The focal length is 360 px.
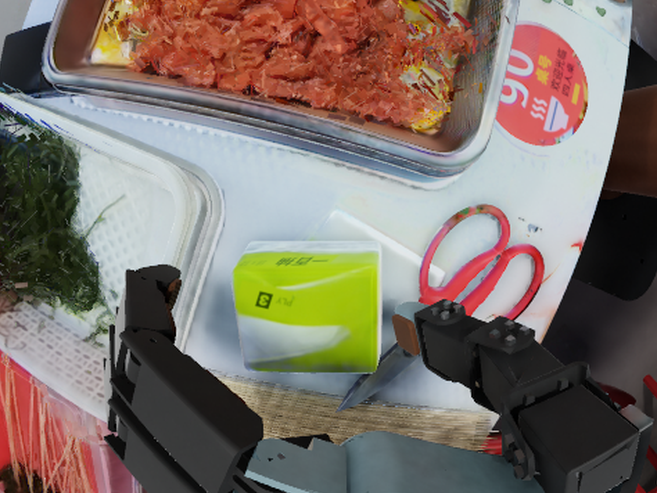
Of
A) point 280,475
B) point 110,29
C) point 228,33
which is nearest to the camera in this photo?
point 280,475

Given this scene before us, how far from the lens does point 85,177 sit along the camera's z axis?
0.883ft

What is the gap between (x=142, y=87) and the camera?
0.21 meters

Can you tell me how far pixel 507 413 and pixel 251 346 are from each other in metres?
0.18

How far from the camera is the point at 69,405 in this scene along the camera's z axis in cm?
25.7

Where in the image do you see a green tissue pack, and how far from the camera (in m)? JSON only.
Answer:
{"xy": [319, 326], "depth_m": 0.231}

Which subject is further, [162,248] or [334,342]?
[162,248]

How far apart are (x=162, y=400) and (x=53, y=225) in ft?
0.90

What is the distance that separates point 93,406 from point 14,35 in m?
0.38

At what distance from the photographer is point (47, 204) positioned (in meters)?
0.25

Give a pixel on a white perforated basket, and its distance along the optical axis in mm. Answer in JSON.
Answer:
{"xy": [149, 191], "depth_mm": 269}

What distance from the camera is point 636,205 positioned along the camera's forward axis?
19.47 inches

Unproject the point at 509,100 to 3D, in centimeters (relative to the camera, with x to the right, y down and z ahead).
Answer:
(13.9, -11.2, 23.9)

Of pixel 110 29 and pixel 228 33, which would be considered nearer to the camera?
pixel 228 33

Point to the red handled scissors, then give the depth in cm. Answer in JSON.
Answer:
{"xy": [487, 288], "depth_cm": 26.1}

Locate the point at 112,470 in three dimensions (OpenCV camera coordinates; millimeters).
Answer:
(-256, 268, 321)

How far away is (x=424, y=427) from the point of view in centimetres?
30.1

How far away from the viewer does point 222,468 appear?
7.3cm

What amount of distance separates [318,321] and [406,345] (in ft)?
0.24

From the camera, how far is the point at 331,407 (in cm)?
30.2
